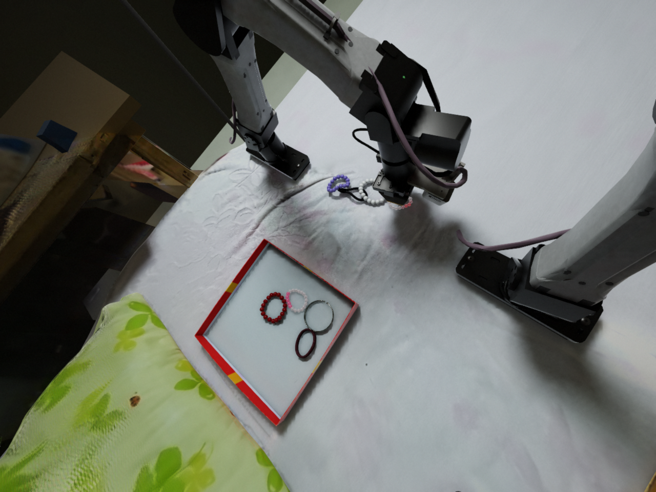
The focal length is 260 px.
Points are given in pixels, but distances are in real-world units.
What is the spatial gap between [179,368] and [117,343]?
0.151m

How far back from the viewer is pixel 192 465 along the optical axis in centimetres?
43.8

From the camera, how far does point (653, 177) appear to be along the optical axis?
16.6 centimetres

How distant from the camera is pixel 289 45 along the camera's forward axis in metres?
0.303

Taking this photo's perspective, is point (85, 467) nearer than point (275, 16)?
No

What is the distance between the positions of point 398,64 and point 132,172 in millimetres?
1022

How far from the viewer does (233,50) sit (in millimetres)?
359

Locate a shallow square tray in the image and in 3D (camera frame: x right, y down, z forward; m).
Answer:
(270, 377), at (-0.117, 0.268, 0.531)

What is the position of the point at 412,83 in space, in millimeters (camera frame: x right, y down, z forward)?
(102, -195, 314)

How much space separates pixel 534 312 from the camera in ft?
1.363

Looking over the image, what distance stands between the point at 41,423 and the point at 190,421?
0.356 meters

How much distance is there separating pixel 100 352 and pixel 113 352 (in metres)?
0.042

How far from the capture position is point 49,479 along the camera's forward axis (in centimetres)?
47.6

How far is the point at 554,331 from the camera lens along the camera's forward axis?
16.41 inches

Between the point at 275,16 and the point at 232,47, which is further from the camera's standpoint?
the point at 232,47

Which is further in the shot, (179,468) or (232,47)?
(179,468)

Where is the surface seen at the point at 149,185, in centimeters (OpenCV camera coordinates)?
(-87.7, -29.6, 128.2)

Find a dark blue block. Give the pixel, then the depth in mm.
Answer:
[51, 128], 553 mm

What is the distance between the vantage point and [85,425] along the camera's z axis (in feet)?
1.607
